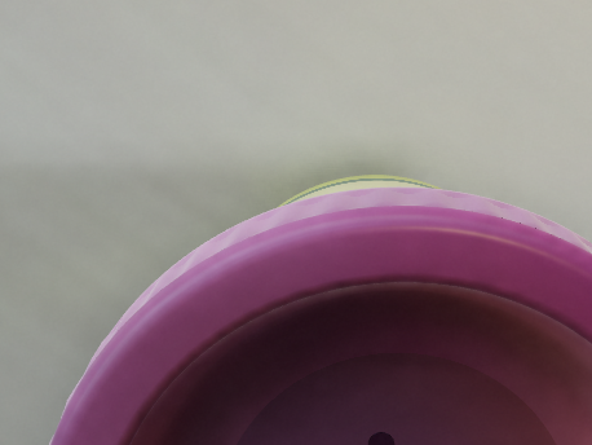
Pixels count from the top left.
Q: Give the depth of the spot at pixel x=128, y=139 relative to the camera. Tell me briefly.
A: Close to 12.3 cm.
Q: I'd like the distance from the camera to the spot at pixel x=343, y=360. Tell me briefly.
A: 7.7 cm or so.
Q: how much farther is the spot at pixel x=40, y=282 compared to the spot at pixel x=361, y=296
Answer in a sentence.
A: Depth difference is 5.2 cm.
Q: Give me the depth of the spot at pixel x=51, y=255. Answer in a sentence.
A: It's about 12.7 cm away.
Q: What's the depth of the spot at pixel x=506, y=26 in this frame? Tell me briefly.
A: Depth: 11.9 cm.
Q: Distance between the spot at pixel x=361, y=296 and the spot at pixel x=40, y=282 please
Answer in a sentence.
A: They're about 6.3 cm apart.
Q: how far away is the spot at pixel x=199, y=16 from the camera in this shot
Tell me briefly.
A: Somewhere near 12.0 cm.
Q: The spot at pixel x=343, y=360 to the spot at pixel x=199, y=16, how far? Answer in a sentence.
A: They're about 5.6 cm apart.
